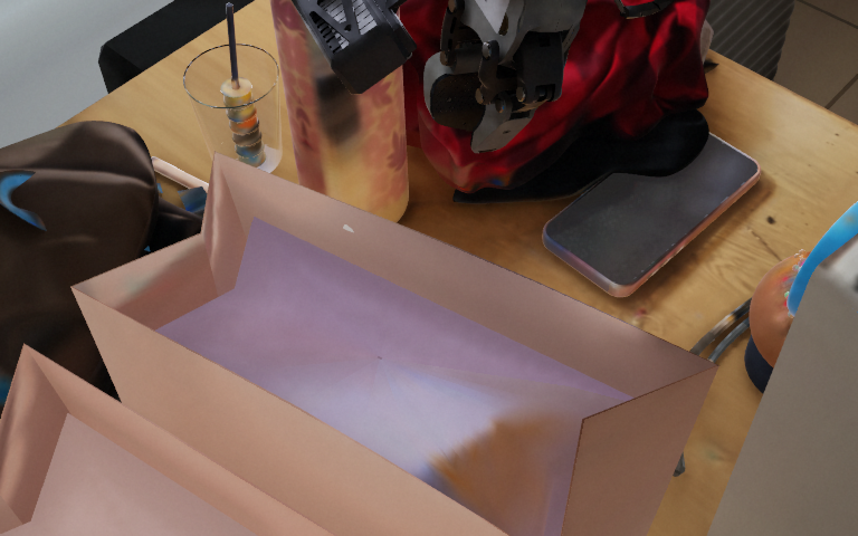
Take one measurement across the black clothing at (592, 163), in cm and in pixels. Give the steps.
Actual span ≈ 19.6 cm
Edges: (452, 199), (708, 135)
Span in the image = √((708 − 452)² + (199 − 135)²) = 264 px
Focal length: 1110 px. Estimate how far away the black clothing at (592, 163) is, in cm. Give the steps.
Distance = focal length × actual span ÷ span in the image = 1110 × 19.6 ÷ 264 = 82.4 cm
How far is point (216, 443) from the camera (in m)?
0.480
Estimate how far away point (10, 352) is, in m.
0.642
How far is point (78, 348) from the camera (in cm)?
66.2
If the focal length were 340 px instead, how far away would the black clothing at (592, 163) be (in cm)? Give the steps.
Distance = focal length × actual span ÷ span in the image = 340 × 19.6 ÷ 264 = 25.2 cm
